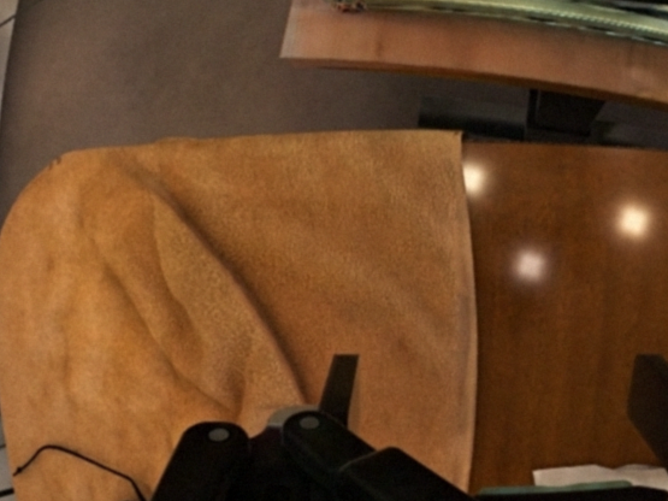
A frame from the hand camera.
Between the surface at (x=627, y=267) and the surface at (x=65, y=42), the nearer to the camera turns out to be the surface at (x=627, y=267).
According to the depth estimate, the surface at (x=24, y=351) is 58.3 cm from the camera.
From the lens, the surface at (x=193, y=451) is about 9.9 cm away.
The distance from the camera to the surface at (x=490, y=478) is 42.5 cm.
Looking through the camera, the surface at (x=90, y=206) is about 51.2 cm away.
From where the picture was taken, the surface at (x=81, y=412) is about 55.3 cm away.
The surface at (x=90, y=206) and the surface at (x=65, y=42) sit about 131.7 cm from each other.
